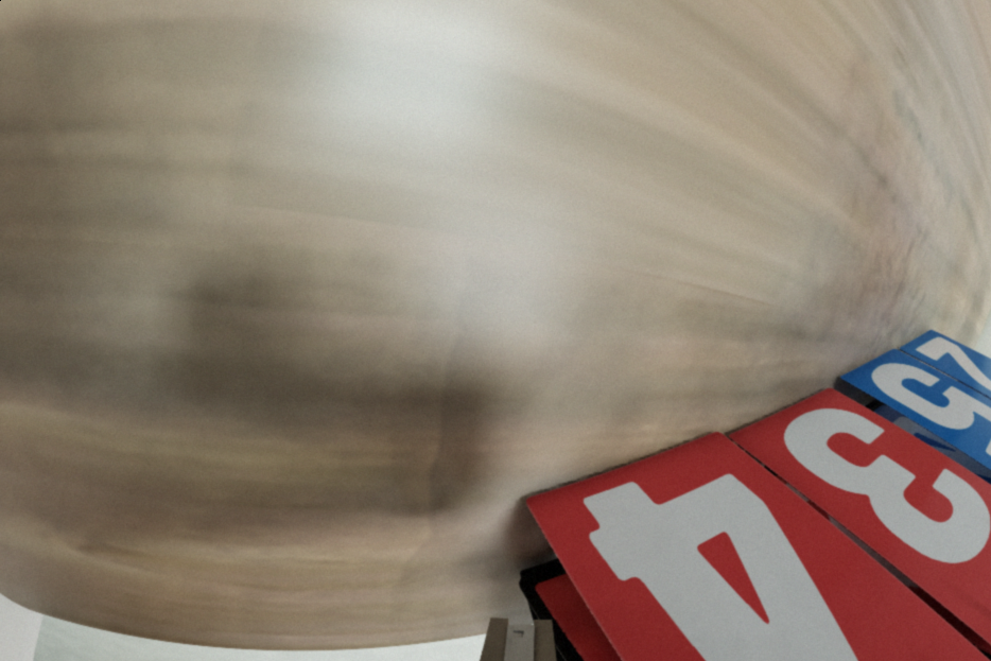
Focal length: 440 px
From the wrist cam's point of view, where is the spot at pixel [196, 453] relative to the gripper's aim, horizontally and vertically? left 8.1 centimeters, up 3.2 centimeters
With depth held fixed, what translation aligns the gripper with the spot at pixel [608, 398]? right 2.4 centimeters, up 4.0 centimeters
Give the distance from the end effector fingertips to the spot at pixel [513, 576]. 8.6 centimeters
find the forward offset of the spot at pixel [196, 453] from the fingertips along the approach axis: 1.1 centimeters
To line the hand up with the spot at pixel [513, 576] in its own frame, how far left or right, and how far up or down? left 0.7 centimeters, down 3.6 centimeters
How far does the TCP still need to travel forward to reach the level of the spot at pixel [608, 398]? 5.7 centimeters
